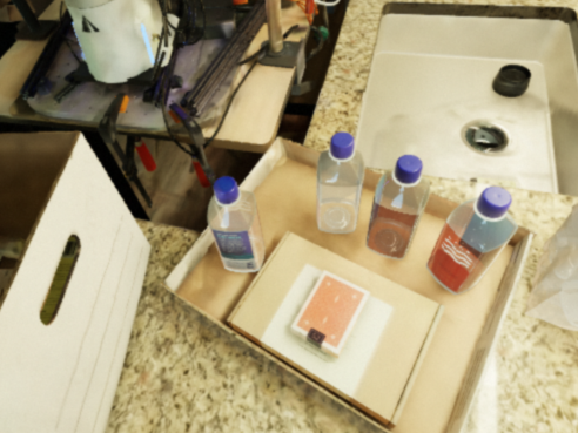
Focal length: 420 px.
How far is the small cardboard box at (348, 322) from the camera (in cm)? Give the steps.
Physical size ≈ 23.2 cm
Endpoints: (261, 268), (420, 368)
Size in pixels = √((420 - 261)² + (368 - 268)²) = 188 px
Depth = focal length · physical size / size in pixels = 420 · 23.2 / 188 = 51.8 cm
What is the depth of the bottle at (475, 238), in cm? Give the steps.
Physical size ≈ 7.1 cm
Endpoints: (446, 218), (498, 255)
Size in pixels = √((498 - 446)² + (255 - 218)²) = 64 px
Depth = focal length · physical size / size in pixels = 420 · 7.1 / 64 = 46.6 cm
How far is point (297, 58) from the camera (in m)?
0.82
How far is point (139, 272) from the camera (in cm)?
63.9
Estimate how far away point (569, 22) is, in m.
0.90
